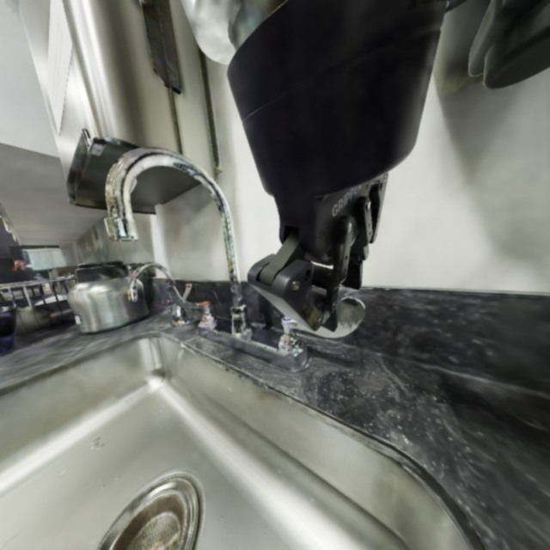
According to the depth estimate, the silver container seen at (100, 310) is 402 millimeters from the camera.
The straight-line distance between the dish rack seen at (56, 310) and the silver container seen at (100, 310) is 245 millimeters.
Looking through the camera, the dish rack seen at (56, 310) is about 489 millimeters away.
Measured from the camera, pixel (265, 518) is 187 millimeters away.
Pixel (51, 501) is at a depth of 217 millimeters.
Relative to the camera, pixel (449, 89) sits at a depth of 161 millimeters.
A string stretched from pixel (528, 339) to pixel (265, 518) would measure 341 millimeters.
